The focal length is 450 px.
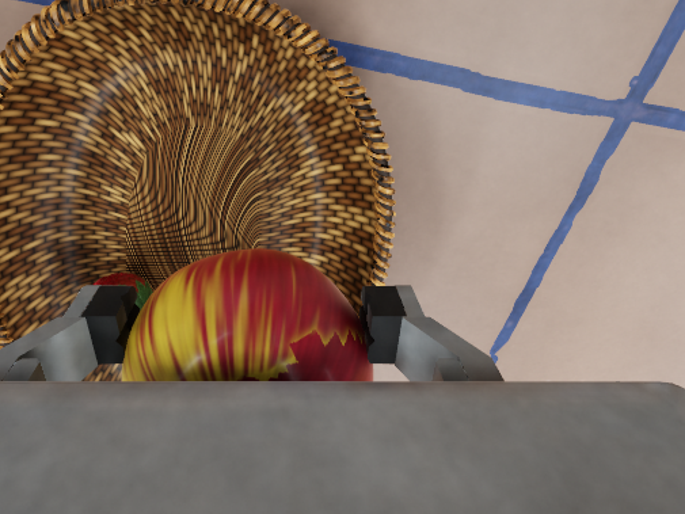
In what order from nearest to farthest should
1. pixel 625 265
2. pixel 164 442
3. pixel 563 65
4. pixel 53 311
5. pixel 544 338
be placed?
pixel 164 442 < pixel 563 65 < pixel 53 311 < pixel 625 265 < pixel 544 338

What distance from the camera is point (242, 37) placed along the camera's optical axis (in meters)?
0.19

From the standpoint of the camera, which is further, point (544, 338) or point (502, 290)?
point (544, 338)

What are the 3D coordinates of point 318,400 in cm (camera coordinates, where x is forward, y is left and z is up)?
(8.9, 0.5, -2.7)

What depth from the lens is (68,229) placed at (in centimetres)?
24.4

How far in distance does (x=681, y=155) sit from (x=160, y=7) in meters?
0.28

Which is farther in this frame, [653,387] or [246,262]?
[246,262]

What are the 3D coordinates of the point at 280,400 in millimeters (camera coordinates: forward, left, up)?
(88, 13, -27)

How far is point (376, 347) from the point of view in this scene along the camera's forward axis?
0.437 ft

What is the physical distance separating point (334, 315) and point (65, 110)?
17.7 cm

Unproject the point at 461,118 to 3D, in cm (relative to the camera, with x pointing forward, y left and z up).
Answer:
(24.6, -6.1, 7.4)

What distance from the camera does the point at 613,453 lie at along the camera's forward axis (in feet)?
0.28

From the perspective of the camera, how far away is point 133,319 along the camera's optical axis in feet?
0.43

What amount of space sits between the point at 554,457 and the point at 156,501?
0.07 meters

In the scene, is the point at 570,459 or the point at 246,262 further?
the point at 246,262

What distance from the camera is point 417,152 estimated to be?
25.3cm

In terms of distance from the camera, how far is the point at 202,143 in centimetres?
23.0

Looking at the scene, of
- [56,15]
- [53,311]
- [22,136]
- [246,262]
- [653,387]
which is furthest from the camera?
[53,311]

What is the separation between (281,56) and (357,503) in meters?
0.18

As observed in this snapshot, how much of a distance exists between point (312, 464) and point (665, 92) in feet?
0.90

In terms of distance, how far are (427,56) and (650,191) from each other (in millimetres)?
158

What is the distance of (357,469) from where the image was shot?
0.08 metres

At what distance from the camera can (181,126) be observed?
0.736ft
